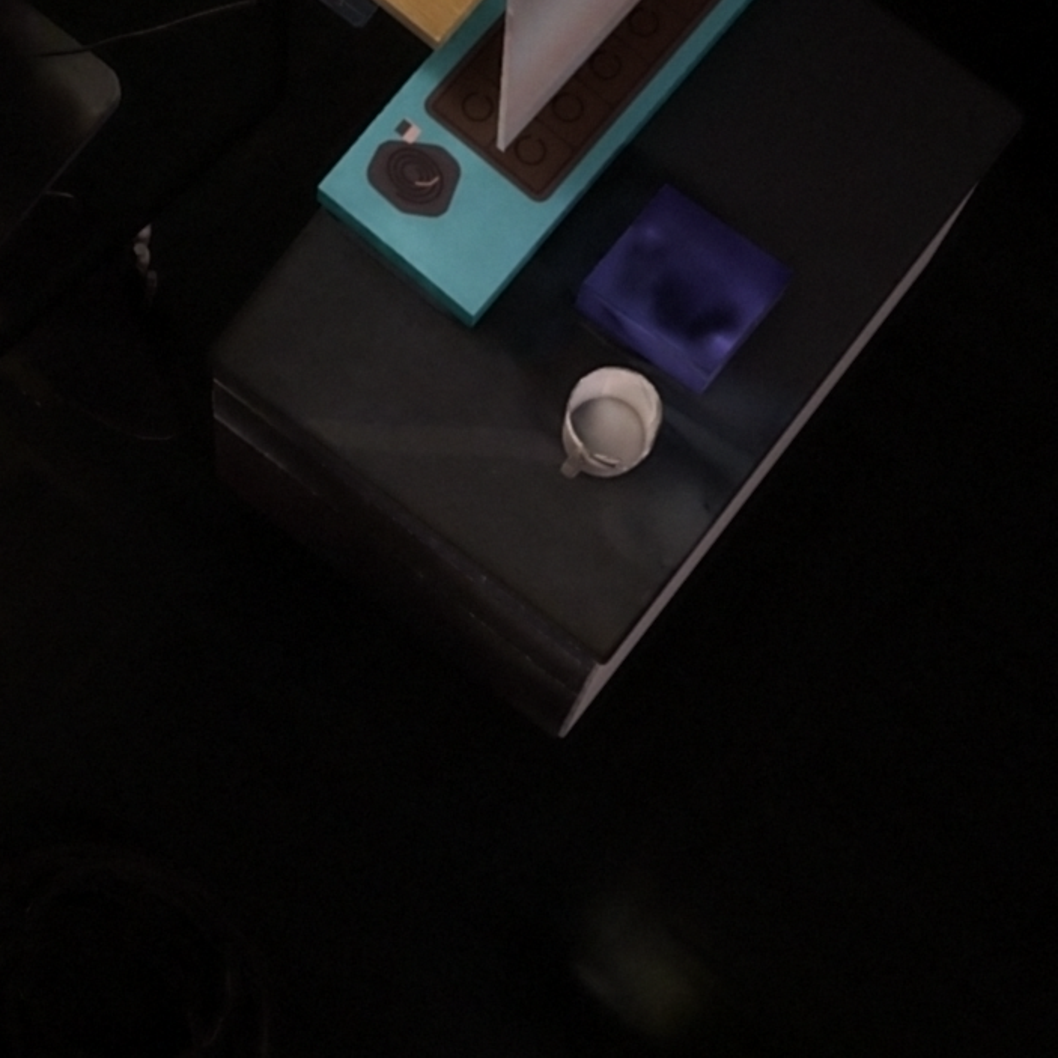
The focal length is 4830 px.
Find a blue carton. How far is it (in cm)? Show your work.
Pixel: (682, 273)
Edge pixels: (616, 242), (748, 335)
Size in pixels = sqrt((748 - 616)^2 + (335 - 242)^2) = 161 px
Real size: about 12.4 cm
Depth = focal length * real size / size in pixels = 4830 * 12.4 / 161 = 372.0 cm
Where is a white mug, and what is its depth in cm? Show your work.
Pixel: (628, 417)
Edge pixels: (564, 421), (660, 425)
Size in pixels = sqrt((660 - 564)^2 + (425 - 421)^2) = 96 px
Real size: about 7.5 cm
Depth = focal length * real size / size in pixels = 4830 * 7.5 / 96 = 377.3 cm
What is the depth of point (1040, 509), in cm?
429.7
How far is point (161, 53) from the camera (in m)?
4.377
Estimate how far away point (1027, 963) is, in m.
4.211
